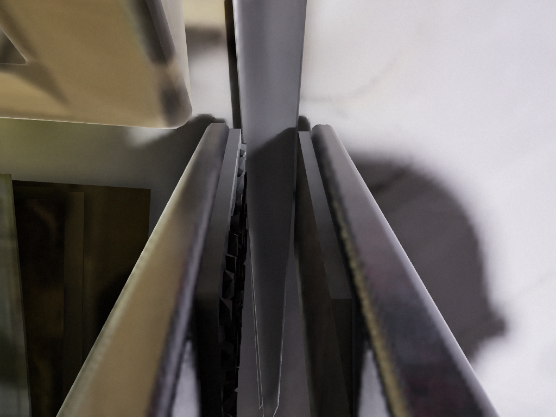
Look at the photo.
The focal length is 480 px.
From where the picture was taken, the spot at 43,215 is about 0.073 m away.
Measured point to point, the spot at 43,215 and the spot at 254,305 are 0.041 m apart.
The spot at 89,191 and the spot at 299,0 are 0.054 m apart.
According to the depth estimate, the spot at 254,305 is 0.093 m from the camera.
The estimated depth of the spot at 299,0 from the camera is 0.091 m.
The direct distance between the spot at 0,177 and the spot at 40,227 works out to 0.011 m.
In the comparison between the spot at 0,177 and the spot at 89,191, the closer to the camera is the spot at 0,177.
